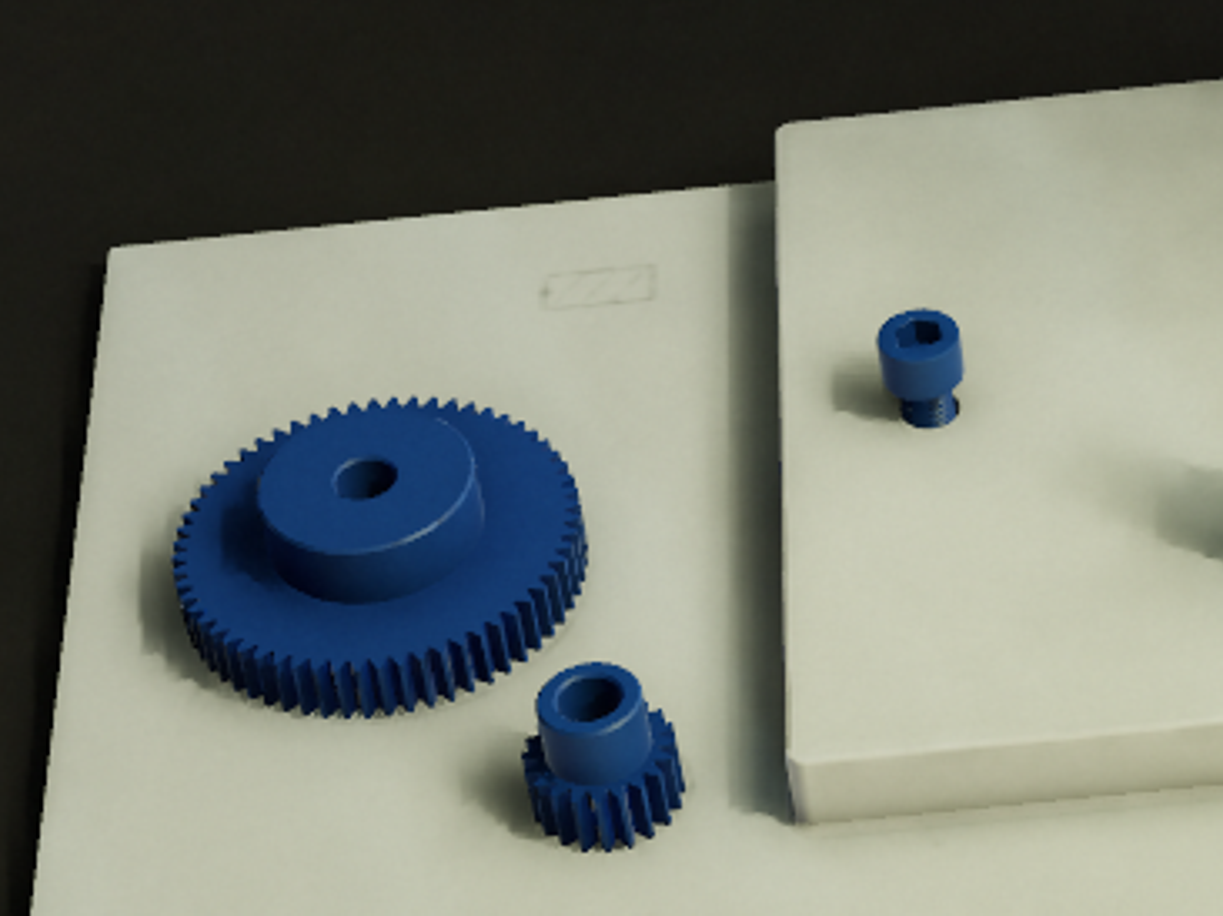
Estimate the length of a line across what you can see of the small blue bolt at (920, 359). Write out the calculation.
True size ≈ 1.8 cm
Endpoints: (914, 311), (930, 427)
Size in the image = √((930 − 914)² + (427 − 311)²) = 117 px
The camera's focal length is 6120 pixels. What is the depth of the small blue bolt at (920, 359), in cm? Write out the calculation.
Depth = focal length × true size ÷ size in the image = 6120 × 1.8 ÷ 117 = 94.2 cm
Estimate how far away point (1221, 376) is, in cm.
93.3
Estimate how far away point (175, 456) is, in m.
0.962
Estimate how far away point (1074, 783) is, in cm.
88.0
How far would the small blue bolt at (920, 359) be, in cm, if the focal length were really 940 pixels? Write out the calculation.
Depth = focal length × true size ÷ size in the image = 940 × 1.8 ÷ 117 = 14.5 cm
